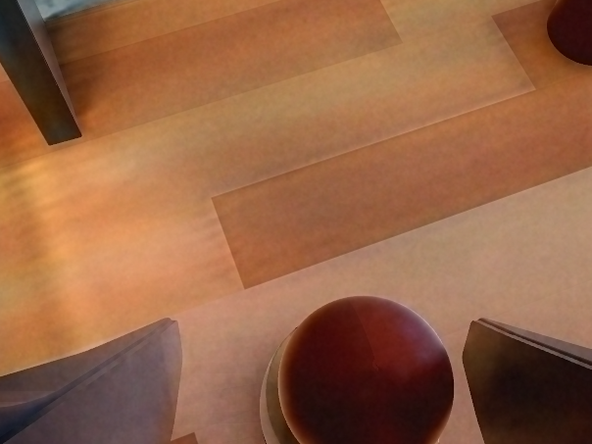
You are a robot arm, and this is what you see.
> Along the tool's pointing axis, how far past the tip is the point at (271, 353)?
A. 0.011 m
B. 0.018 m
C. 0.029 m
C
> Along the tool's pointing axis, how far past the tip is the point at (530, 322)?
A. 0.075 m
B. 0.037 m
B
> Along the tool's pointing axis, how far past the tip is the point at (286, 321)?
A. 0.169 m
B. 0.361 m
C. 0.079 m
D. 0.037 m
D
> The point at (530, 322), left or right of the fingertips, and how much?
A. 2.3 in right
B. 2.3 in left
A
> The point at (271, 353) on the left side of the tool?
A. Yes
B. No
A
